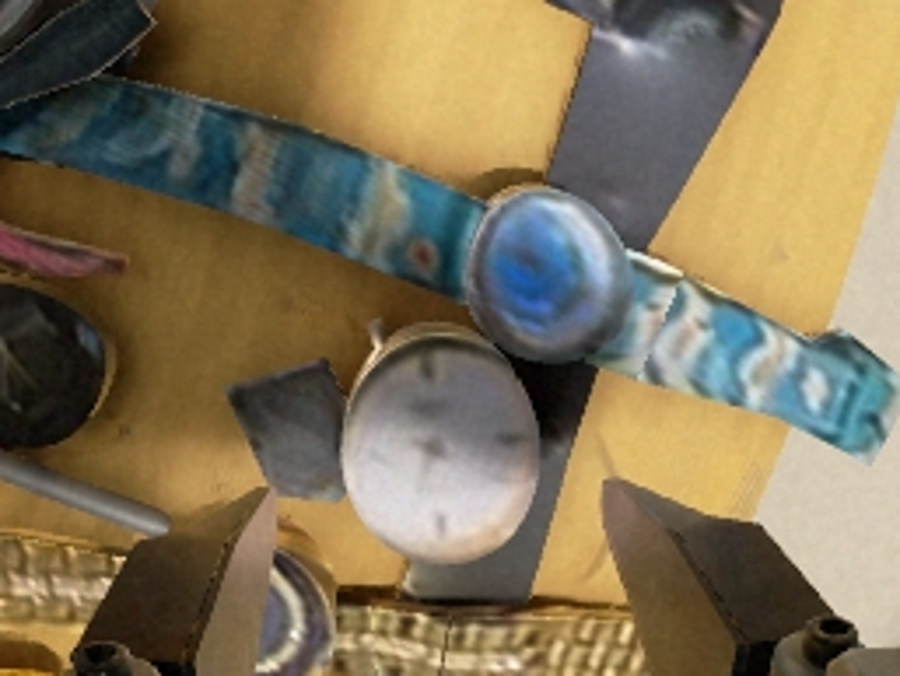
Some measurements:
**Question:** Quick check: width of the watch @ x=464, y=457 (centimetres)?
**Answer:** 3.3 cm.

**Question:** How far are the turquoise watch @ x=148, y=138 and the long black strap @ x=670, y=75 from each other (centimetres)?
**Answer:** 8.9 cm.

**Question:** i need the depth for the watch @ x=464, y=457
I need it in centimetres.
**Answer:** 15.1 cm.

